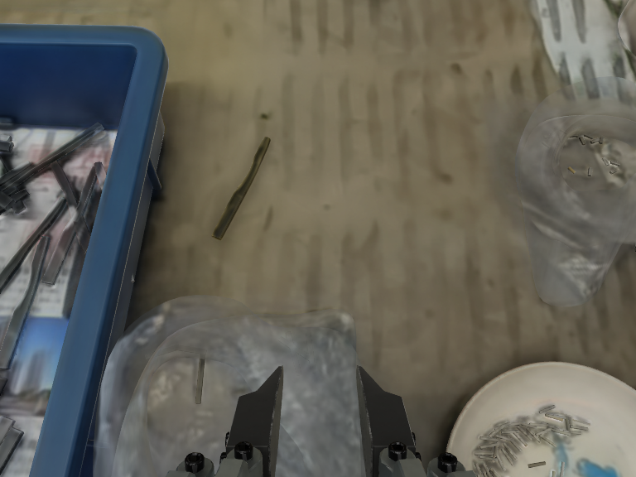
The camera is separated from the white plate at (570, 391) by 11 inches.
Relative to the camera, the thin dark strip at (243, 189) sits at a depth of 13 inches.
In this image, the depth of the clear plastic bag at (578, 217) is roughly 12 inches.
Relative to the camera, the surface at (269, 124) is deeper than the surface at (368, 341) by 2 inches.
For the surface at (12, 438) versus the surface at (509, 174), the deeper object is the surface at (509, 174).
Seen from the camera, the surface at (464, 243) lies at a depth of 13 inches.
